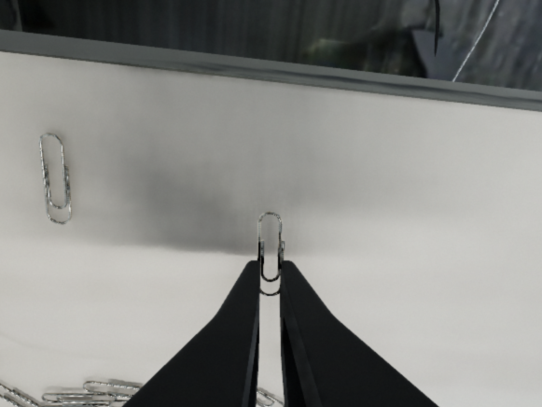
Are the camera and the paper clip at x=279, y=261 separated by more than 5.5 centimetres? Yes
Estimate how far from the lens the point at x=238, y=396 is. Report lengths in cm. About 5.4 centimetres
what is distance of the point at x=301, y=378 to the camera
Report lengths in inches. About 2.8 inches
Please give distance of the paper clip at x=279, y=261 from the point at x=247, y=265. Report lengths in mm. About 9 millimetres
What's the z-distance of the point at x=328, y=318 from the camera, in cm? About 7.6 centimetres
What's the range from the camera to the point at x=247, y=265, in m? About 0.105 metres
